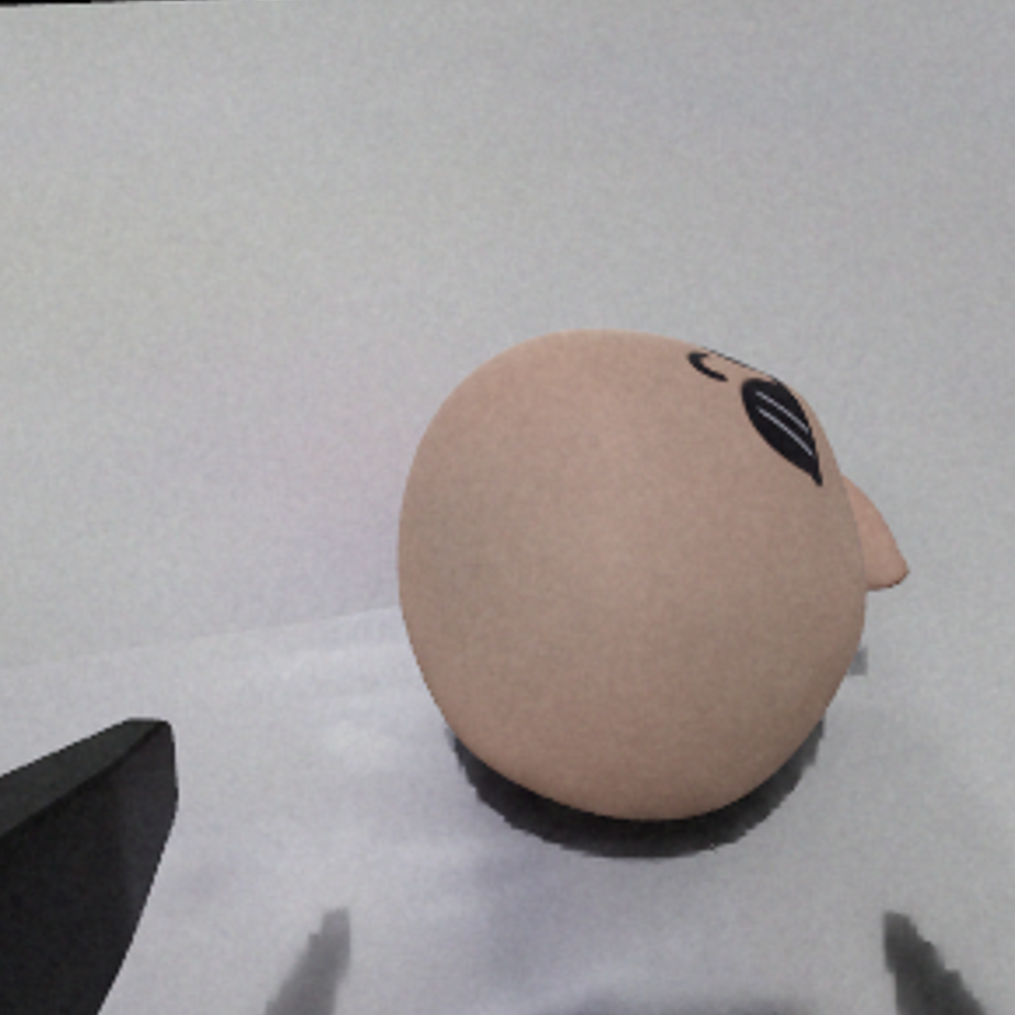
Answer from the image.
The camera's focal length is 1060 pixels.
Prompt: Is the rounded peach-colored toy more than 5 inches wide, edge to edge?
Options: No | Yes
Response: No

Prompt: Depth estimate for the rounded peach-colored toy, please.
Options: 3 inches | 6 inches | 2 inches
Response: 6 inches

